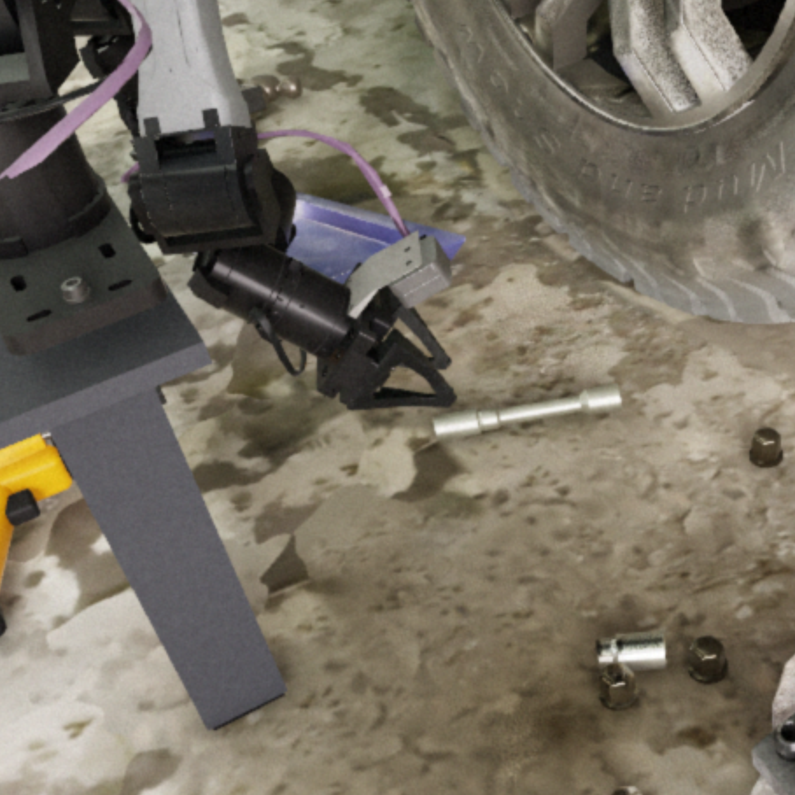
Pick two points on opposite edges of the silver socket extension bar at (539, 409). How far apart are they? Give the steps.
Actual size ≈ 15.1 cm
Edges: (434, 428), (619, 396)
Size in the image = √((619 − 434)² + (428 − 396)²) = 188 px
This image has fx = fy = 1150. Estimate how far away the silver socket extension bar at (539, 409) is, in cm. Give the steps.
Depth = focal length × actual size / size in the image = 1150 × 15.1 / 188 = 92.4 cm
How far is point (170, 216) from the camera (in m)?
0.759
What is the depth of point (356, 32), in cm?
167.4
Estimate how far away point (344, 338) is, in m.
0.841
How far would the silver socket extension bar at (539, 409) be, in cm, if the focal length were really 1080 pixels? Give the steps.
Depth = focal length × actual size / size in the image = 1080 × 15.1 / 188 = 86.7 cm
